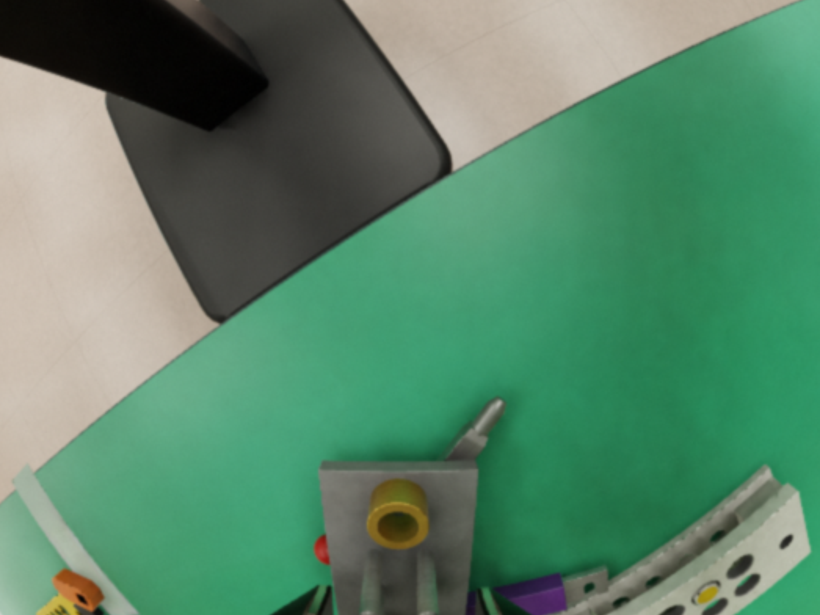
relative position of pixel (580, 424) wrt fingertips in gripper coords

right: 7.5 centimeters / up: 6.9 centimeters / forward: 2.5 centimeters

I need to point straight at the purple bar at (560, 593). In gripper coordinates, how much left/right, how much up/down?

right: 7.6 centimeters / down: 2.0 centimeters

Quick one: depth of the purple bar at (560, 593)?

17.0 centimeters

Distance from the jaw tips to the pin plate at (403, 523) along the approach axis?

1.1 centimeters

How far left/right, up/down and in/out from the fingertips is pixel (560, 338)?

right: 6.2 centimeters / up: 10.6 centimeters / forward: 1.7 centimeters

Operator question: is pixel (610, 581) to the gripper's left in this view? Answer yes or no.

no

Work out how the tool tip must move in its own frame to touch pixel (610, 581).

right: 10.8 centimeters / down: 2.3 centimeters / forward: 4.4 centimeters

